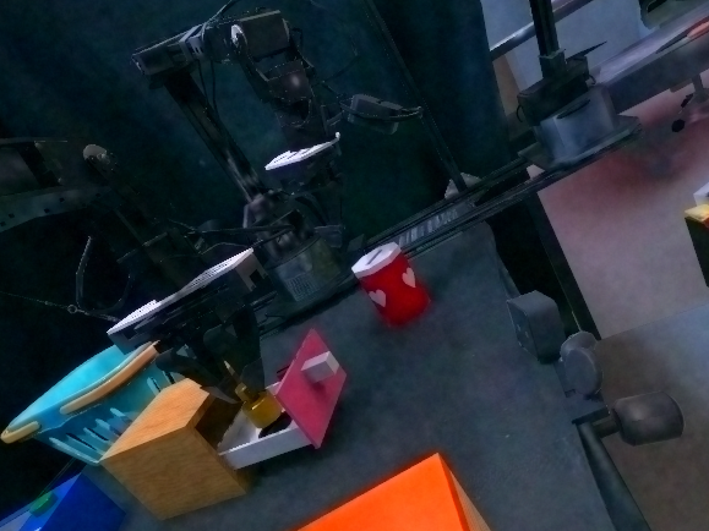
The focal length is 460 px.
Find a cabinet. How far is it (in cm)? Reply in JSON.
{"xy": [179, 469], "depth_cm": 43.9}
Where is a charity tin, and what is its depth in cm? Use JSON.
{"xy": [392, 297], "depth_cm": 56.5}
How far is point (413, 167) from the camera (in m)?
0.946
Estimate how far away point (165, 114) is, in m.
0.917
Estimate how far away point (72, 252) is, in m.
0.960
